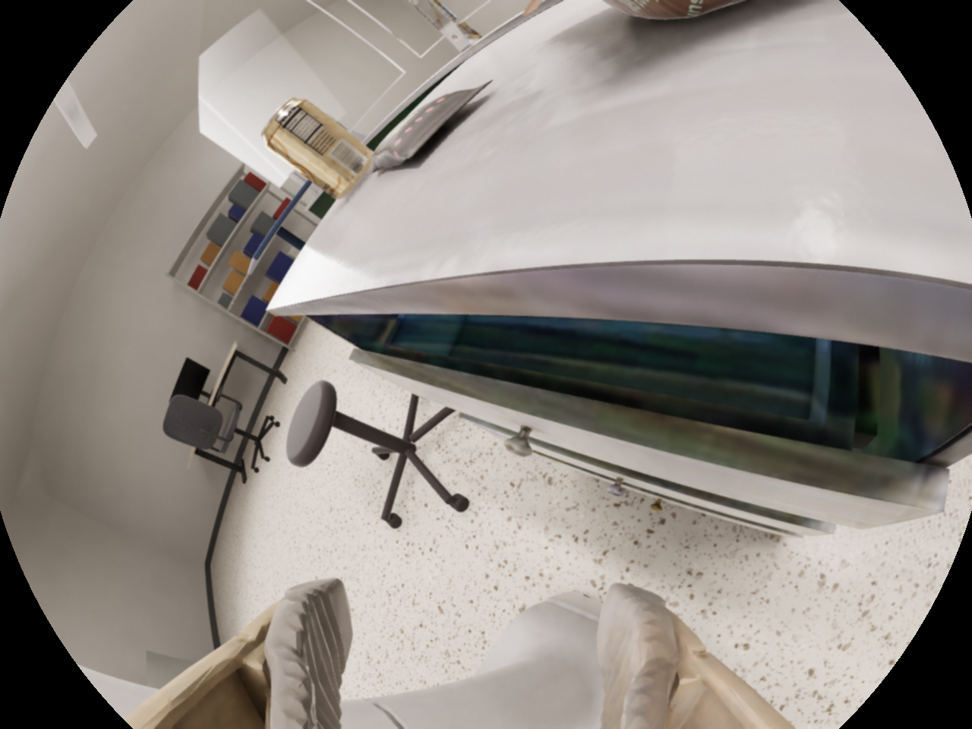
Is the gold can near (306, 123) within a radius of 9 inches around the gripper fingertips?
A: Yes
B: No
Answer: B: No
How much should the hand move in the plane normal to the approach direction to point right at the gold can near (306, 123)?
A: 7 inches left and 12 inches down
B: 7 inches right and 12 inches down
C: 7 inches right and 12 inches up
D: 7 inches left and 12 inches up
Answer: D: 7 inches left and 12 inches up
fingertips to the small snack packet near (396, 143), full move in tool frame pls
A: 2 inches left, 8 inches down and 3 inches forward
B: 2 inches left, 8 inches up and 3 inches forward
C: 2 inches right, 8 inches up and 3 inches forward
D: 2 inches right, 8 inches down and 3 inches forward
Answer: B: 2 inches left, 8 inches up and 3 inches forward
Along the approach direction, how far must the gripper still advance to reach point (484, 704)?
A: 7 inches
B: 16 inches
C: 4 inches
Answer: A: 7 inches
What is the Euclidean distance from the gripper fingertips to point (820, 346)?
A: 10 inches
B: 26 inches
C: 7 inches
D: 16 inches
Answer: A: 10 inches
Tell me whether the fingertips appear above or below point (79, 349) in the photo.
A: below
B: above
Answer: A: below
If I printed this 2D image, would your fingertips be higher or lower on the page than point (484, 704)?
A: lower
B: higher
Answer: B: higher
